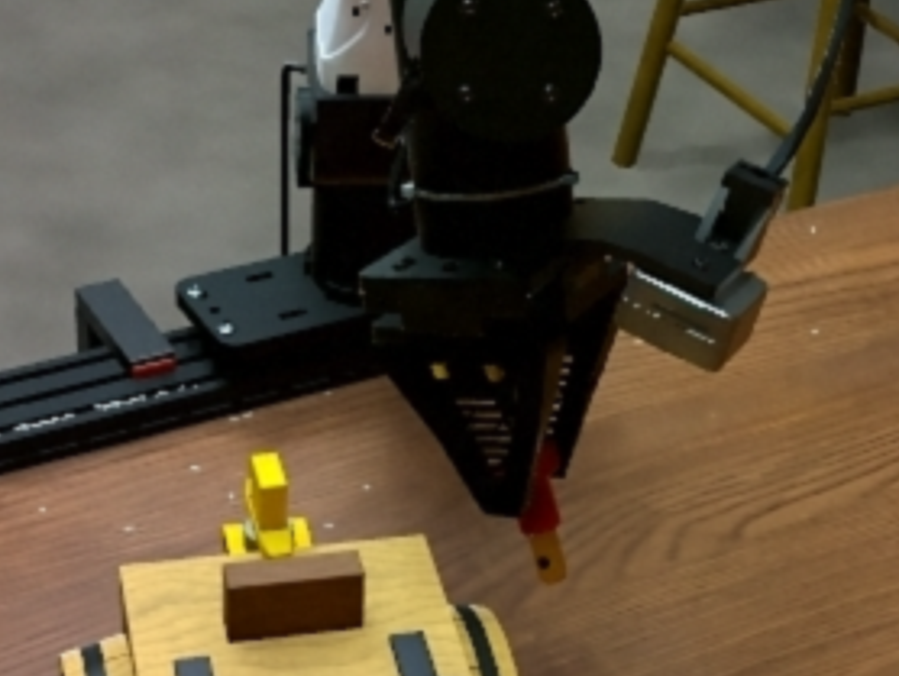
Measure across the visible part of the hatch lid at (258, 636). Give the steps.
Physical span ≈ 10.7 cm
Opposite edges: (132, 652), (449, 614)
Span in pixels = sqrt((449 - 132)^2 + (652 - 614)^2) = 319 px
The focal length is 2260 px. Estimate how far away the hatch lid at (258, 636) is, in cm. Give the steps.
Depth = focal length * physical span / span in pixels = 2260 * 10.7 / 319 = 75.8 cm
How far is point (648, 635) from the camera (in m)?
1.08
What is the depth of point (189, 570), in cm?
78.6
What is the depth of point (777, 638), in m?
1.08
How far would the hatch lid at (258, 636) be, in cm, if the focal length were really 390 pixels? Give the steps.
Depth = focal length * physical span / span in pixels = 390 * 10.7 / 319 = 13.1 cm
